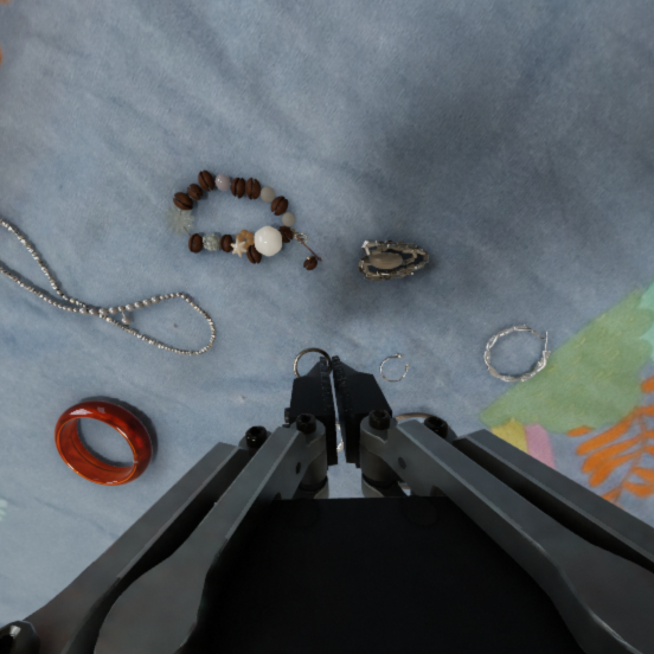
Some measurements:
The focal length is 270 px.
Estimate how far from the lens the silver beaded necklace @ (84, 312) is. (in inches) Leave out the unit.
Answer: 6
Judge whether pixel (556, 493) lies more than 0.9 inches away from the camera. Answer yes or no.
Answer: yes
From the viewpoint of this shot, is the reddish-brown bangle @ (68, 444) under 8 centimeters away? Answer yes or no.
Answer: no
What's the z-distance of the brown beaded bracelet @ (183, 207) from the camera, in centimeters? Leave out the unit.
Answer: 16
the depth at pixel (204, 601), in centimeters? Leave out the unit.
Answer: 3
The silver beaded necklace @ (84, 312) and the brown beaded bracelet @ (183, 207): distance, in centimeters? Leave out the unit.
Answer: 10
